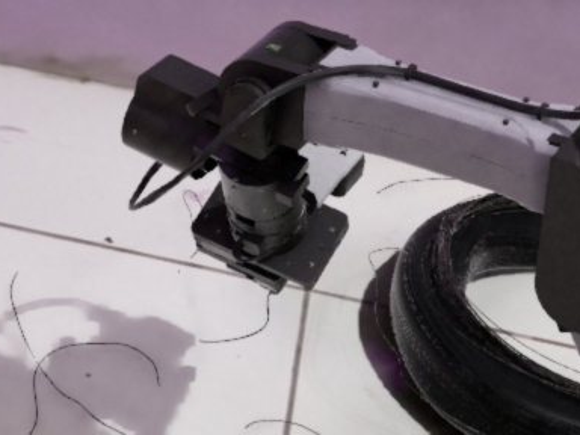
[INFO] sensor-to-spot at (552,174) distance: 124 centimeters
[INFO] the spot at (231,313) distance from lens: 171 centimeters
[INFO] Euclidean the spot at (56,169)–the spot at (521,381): 48 centimeters
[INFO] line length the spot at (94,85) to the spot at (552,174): 79 centimeters
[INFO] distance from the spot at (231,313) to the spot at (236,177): 35 centimeters
